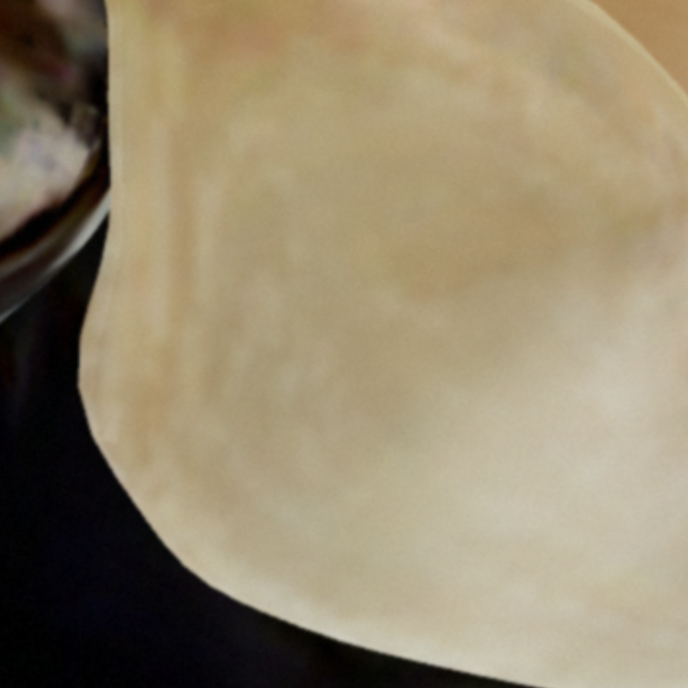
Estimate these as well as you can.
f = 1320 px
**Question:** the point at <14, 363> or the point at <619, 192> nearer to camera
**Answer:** point at <619, 192>

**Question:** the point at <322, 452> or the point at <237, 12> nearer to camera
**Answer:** point at <237, 12>

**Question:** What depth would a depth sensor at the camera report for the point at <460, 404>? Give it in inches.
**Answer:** 11.9

